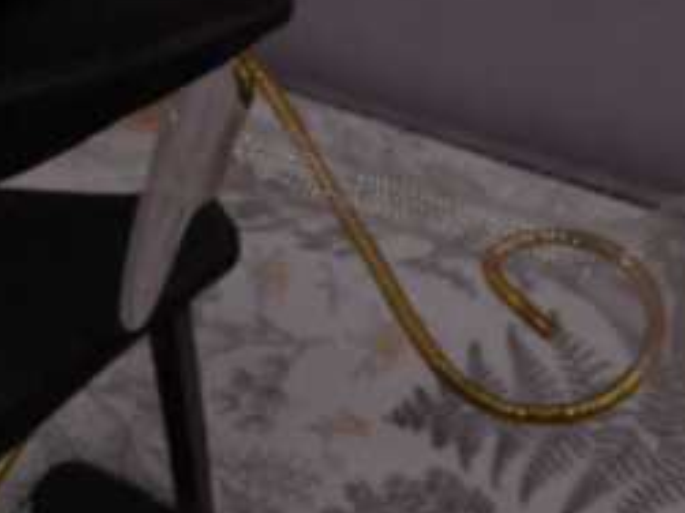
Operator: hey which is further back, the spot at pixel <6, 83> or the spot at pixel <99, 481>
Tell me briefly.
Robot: The spot at pixel <99, 481>.
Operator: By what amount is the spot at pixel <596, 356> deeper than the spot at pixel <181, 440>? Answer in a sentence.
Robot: It's 18.9 centimeters deeper.
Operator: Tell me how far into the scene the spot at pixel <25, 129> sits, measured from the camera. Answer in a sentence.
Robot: I'd say 24.5 centimeters.
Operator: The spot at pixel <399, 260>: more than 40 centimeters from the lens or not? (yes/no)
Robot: yes
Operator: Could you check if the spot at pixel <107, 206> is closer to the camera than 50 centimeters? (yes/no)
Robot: yes
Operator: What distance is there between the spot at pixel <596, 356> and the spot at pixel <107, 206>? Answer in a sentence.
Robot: My estimate is 44.7 centimeters.
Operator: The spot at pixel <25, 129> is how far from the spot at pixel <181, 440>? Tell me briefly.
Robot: About 32.7 centimeters, straight-line.
